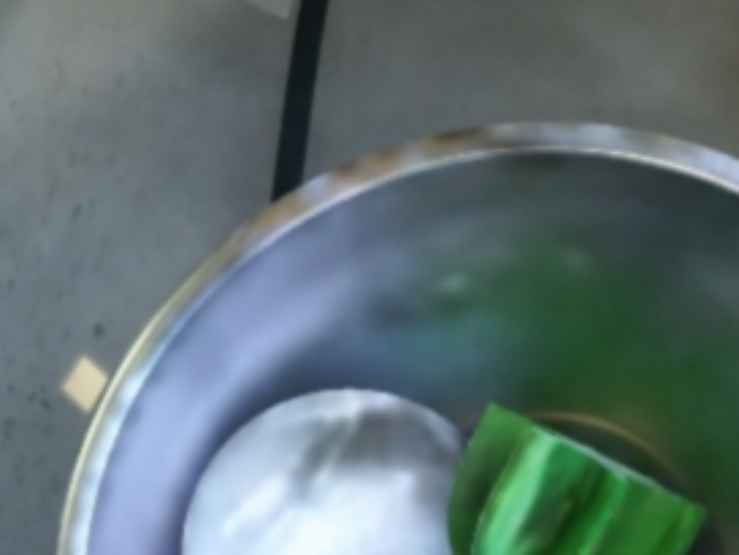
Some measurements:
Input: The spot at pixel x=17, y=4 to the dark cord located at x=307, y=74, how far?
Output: roughly 0.168 metres
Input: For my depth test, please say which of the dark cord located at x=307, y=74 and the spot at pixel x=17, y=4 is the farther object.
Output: Looks like the spot at pixel x=17, y=4.
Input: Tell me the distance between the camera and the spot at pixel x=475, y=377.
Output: 0.219 metres or so.
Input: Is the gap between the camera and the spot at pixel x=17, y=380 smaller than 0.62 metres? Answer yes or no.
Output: yes
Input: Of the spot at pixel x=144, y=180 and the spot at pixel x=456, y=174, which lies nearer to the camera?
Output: Pretty sure it's the spot at pixel x=456, y=174.
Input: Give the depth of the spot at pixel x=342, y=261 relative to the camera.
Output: Its depth is about 0.187 metres.
